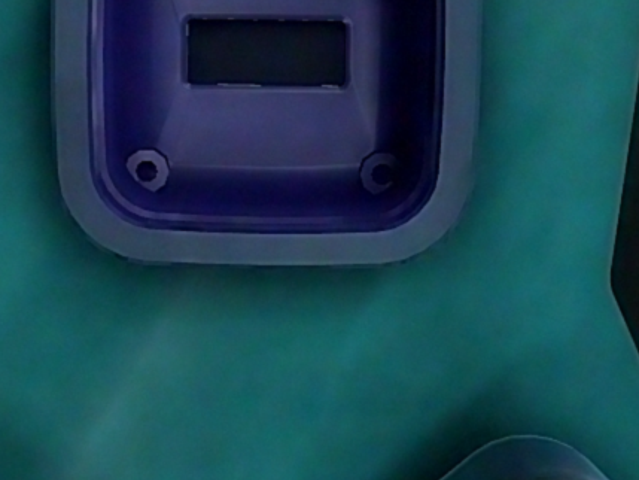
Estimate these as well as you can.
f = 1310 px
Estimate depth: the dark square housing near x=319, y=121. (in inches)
4.2 inches
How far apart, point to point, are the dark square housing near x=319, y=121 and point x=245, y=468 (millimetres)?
32 millimetres
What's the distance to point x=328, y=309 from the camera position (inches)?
4.5 inches
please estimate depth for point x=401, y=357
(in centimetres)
11.5 centimetres
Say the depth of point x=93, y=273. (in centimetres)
11.2 centimetres
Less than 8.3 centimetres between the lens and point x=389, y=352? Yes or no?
no
